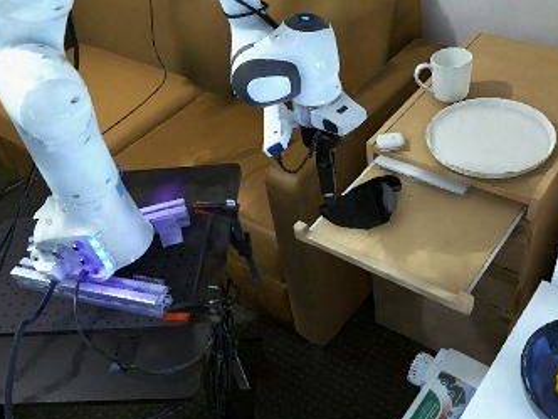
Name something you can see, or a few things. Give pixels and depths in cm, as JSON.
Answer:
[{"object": "white flat strip", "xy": [437, 180], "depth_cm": 126.4}, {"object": "open nightstand drawer", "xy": [449, 249], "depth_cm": 113.5}, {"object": "white mug", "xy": [444, 69], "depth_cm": 134.7}, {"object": "white plate", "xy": [506, 147], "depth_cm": 125.8}]

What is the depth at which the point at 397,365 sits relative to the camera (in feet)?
5.742

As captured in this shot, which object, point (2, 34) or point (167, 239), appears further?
point (167, 239)

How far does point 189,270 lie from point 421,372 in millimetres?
463

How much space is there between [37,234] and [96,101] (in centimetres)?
122.4

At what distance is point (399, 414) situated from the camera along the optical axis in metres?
1.637

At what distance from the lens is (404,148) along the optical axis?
4.335ft

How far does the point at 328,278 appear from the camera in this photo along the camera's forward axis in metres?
1.620

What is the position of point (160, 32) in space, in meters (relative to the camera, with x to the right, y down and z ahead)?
(-0.425, -0.633, 2.253)

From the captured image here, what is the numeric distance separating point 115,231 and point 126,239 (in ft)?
0.101

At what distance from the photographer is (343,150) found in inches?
57.09

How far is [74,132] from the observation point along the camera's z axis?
844 millimetres

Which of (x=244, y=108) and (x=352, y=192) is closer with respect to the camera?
(x=352, y=192)

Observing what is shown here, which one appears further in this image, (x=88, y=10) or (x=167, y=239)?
(x=88, y=10)

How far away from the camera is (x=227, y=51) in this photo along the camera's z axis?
206.6cm

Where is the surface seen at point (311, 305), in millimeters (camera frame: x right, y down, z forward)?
(90, 260, 1626)

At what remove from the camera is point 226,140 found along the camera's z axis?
192.0cm

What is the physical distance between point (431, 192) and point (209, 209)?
0.458m
